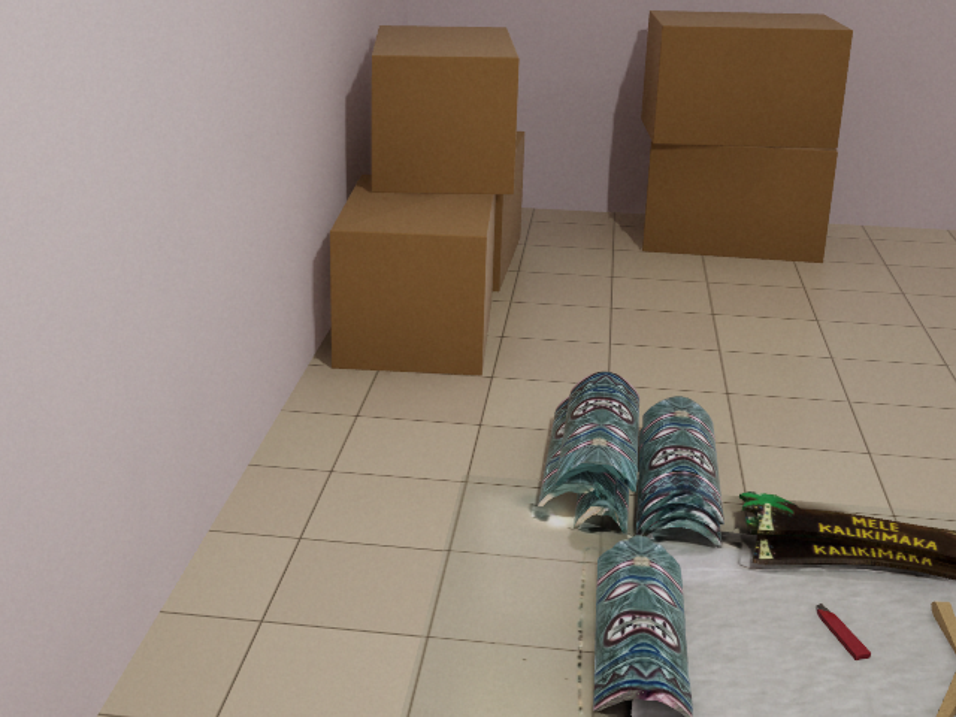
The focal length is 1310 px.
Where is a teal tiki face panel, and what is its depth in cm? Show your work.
Location: (683, 444)
Endpoints: (642, 460), (716, 460)
Span in pixels = 716 - 642 = 74 px
Actual span ~ 16.0 cm
Depth = focal length * actual span / span in pixels = 1310 * 16.0 / 74 = 283.2 cm
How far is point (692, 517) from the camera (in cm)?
260.1
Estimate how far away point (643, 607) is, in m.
2.290
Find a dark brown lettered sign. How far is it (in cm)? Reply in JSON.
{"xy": [950, 542], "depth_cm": 256.1}
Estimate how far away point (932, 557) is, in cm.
254.0
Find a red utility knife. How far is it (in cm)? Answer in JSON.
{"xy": [847, 635], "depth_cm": 231.6}
